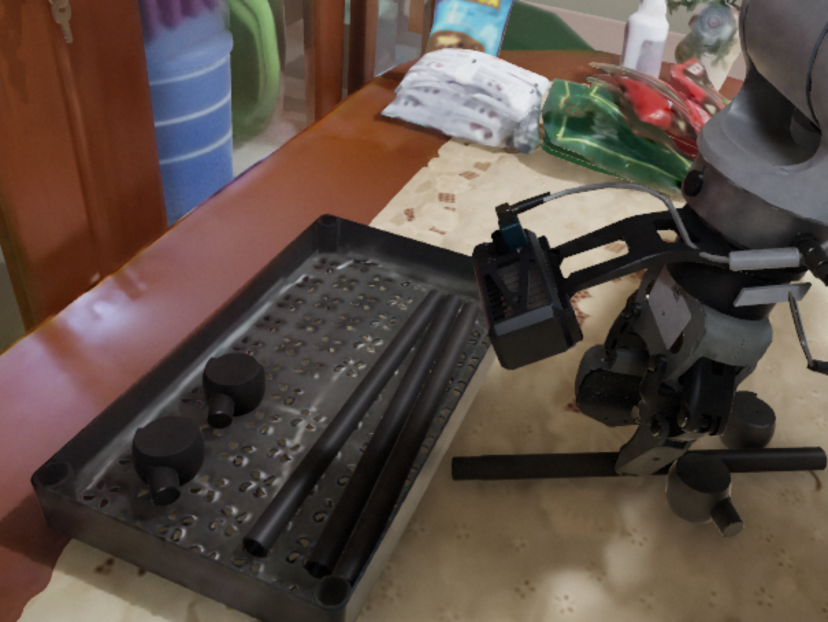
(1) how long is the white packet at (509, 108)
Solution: 0.147m
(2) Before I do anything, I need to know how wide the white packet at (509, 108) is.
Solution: 0.096m
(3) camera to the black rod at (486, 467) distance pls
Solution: 0.431m
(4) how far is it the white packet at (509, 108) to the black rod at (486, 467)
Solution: 0.425m
